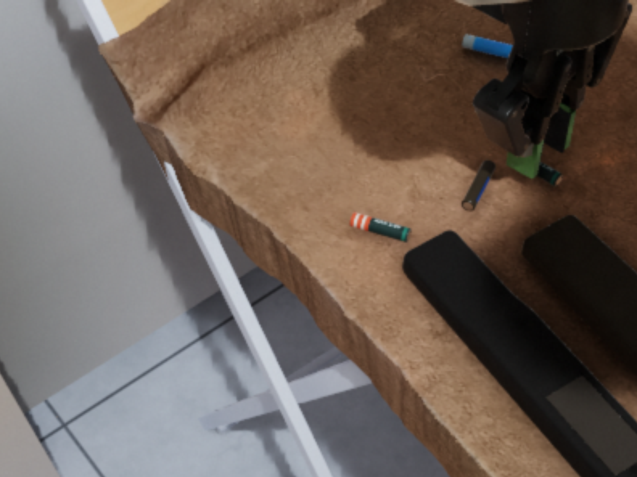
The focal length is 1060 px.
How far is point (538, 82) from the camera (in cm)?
66.4
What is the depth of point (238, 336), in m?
1.651
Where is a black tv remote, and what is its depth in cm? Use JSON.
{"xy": [484, 313], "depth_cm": 69.5}
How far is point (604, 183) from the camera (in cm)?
76.9
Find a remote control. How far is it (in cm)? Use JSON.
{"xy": [616, 304], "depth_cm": 69.2}
